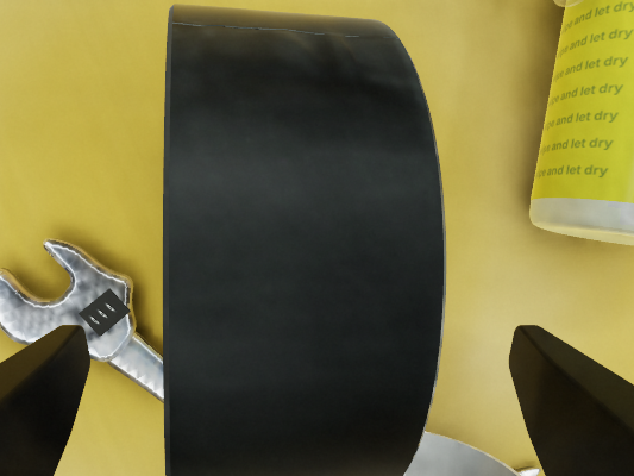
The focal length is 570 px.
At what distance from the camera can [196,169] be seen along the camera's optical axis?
9.3cm

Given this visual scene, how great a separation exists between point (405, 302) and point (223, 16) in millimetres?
70

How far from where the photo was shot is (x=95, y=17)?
20.2 cm

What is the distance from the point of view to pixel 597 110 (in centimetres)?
19.6

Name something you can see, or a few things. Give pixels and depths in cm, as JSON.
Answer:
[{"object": "black tape roll", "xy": [268, 319], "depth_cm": 9.4}, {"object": "silver wrench", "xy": [107, 326], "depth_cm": 19.7}]

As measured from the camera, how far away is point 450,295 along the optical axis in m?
0.238

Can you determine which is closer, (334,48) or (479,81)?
(334,48)

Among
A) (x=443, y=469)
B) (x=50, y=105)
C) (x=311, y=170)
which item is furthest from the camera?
(x=443, y=469)

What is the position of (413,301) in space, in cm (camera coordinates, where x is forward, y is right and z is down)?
(10.0, 1.7, 1.1)

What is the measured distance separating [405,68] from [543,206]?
0.395ft

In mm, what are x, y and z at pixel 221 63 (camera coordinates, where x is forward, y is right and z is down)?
(104, -17, -32)

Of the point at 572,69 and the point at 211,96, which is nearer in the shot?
the point at 211,96

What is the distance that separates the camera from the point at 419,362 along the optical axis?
0.335ft

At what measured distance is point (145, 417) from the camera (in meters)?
0.213

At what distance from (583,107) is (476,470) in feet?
0.460

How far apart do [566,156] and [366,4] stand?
0.096m

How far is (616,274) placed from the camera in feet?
0.840

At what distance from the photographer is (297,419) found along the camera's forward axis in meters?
0.101
